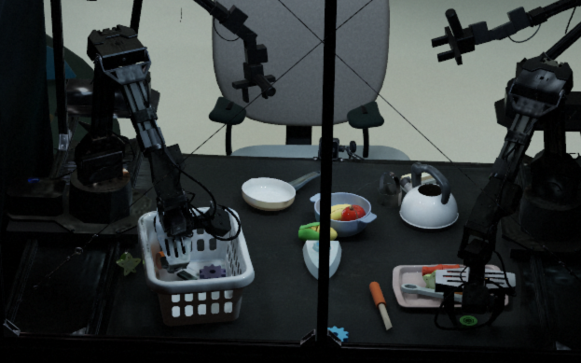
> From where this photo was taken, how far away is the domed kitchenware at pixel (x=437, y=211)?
11.3 feet
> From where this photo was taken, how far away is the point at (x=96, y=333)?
10.3 feet
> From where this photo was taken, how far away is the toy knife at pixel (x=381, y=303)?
10.5 feet
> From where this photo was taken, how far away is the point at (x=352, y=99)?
14.2 feet
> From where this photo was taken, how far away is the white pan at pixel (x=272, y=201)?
11.7 feet
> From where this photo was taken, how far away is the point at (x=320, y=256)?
9.8 feet
